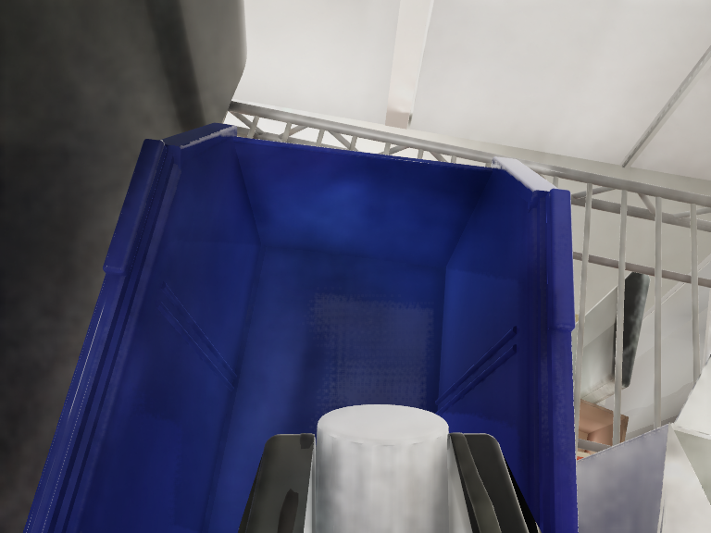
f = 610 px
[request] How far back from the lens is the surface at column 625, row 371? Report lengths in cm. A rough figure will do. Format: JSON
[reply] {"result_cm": 52}
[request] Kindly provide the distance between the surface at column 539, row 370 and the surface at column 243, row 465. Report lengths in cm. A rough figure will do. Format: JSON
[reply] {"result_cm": 16}
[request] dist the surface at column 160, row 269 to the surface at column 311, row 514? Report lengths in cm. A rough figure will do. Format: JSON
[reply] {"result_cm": 12}
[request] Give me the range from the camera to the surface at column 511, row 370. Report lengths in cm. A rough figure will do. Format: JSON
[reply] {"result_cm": 19}
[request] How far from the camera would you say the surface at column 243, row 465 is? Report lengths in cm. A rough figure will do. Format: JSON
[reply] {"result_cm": 27}
